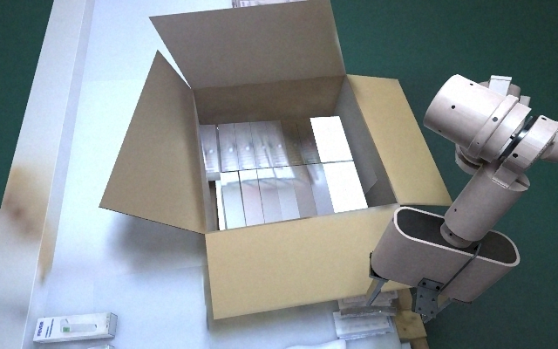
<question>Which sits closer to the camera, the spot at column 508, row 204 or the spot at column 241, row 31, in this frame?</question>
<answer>Looks like the spot at column 508, row 204.</answer>
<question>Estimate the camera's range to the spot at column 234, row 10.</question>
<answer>About 0.805 meters.</answer>
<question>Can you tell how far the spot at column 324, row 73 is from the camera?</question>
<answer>Around 0.942 meters.</answer>
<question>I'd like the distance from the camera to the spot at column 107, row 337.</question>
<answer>Roughly 0.791 meters from the viewpoint.</answer>
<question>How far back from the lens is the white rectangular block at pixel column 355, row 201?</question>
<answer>That's 0.893 meters.</answer>
